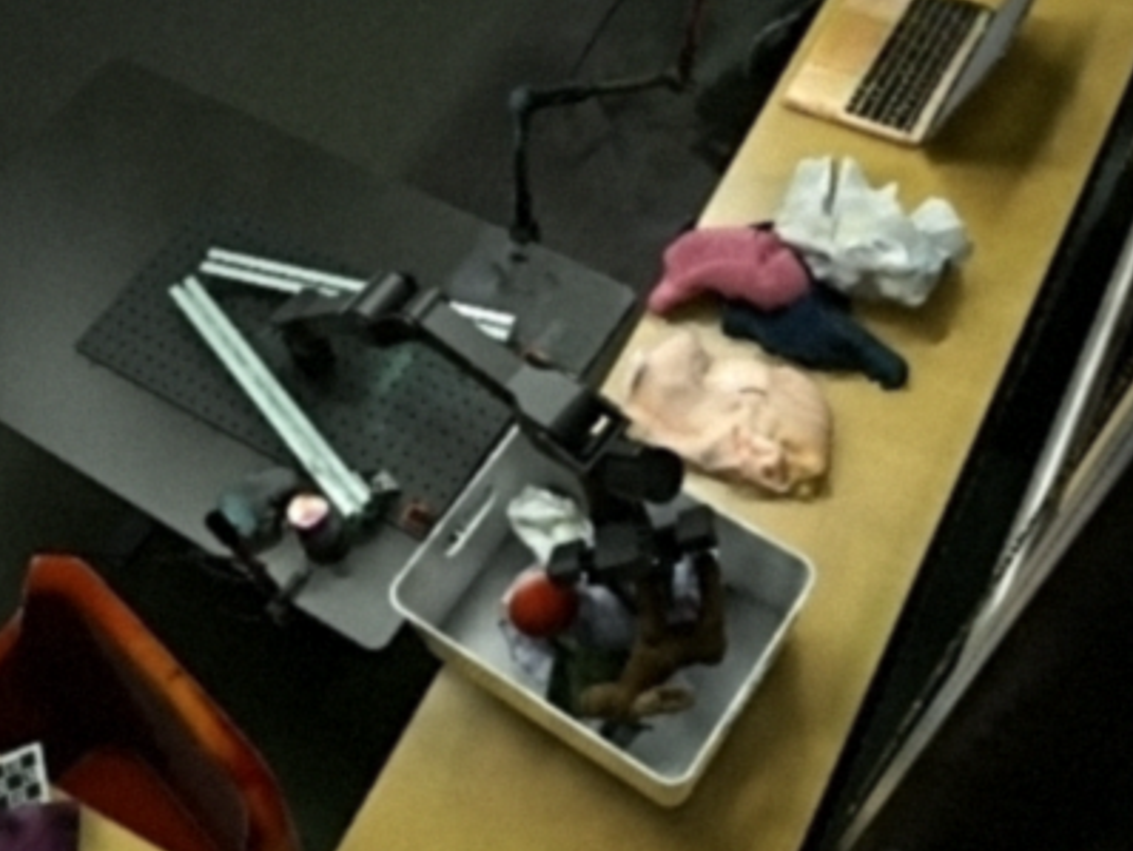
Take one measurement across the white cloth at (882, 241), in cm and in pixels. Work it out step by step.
Physical size ~ 24.8 cm
Endpoints: (780, 195), (950, 273)
Size in the image = sqrt((950 - 780)**2 + (273 - 195)**2) = 187 px
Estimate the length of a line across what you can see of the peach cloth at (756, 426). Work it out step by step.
Physical size ~ 27.3 cm
Endpoints: (623, 378), (831, 453)
Size in the image = sqrt((831 - 623)**2 + (453 - 378)**2) = 221 px
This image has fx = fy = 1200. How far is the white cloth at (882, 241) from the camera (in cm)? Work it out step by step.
Depth = focal length * physical size / size in the image = 1200 * 24.8 / 187 = 159.1 cm
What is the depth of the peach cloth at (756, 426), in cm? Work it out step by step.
Depth = focal length * physical size / size in the image = 1200 * 27.3 / 221 = 148.2 cm
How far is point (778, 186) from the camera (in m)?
1.703
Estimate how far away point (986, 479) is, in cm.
225.1
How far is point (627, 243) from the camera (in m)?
2.619
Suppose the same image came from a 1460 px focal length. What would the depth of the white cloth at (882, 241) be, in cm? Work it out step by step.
Depth = focal length * physical size / size in the image = 1460 * 24.8 / 187 = 193.6 cm
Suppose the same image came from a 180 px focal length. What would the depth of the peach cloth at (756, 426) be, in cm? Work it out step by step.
Depth = focal length * physical size / size in the image = 180 * 27.3 / 221 = 22.2 cm
